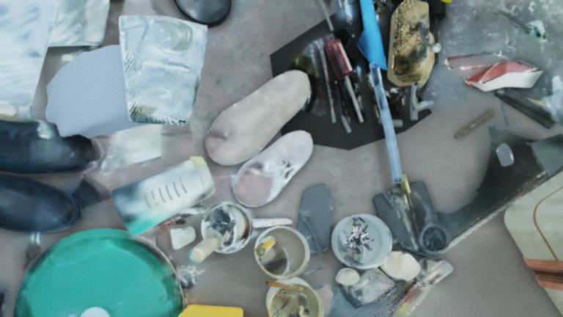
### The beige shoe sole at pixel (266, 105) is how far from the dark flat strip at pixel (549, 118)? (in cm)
49.1

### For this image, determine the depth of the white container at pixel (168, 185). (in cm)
77.5

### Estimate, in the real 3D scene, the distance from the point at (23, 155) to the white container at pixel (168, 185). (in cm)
23.5

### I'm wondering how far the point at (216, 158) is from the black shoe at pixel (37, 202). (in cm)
27.9

